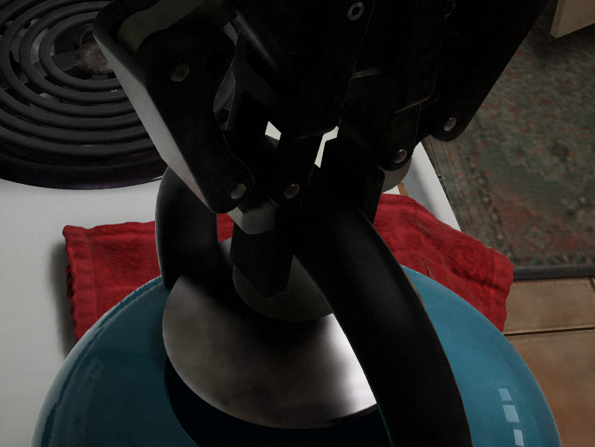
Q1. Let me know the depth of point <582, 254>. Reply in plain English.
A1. That's 1989 millimetres.

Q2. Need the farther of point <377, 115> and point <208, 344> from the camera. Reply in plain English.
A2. Point <208, 344> is more distant.

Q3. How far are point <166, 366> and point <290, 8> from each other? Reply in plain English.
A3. Looks like 170 millimetres.

